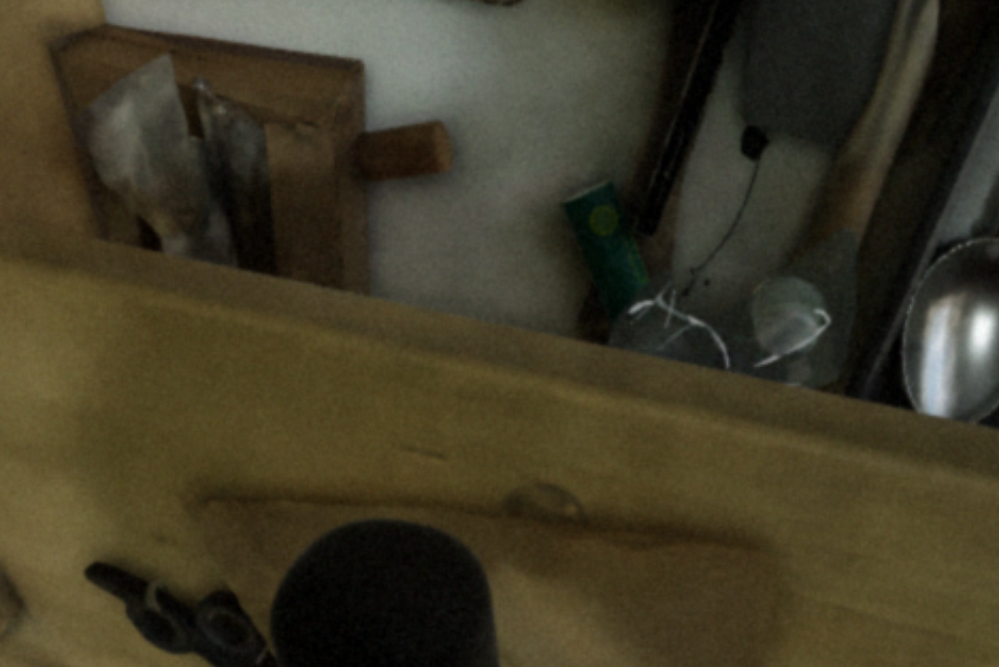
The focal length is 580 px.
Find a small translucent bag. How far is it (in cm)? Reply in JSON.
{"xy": [160, 152], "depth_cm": 27.1}
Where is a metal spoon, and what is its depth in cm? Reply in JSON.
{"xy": [968, 290], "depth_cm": 25.9}
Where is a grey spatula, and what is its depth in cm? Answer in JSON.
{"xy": [840, 5], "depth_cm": 23.1}
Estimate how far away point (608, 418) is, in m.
0.135
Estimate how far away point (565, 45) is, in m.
0.266
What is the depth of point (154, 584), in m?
0.214
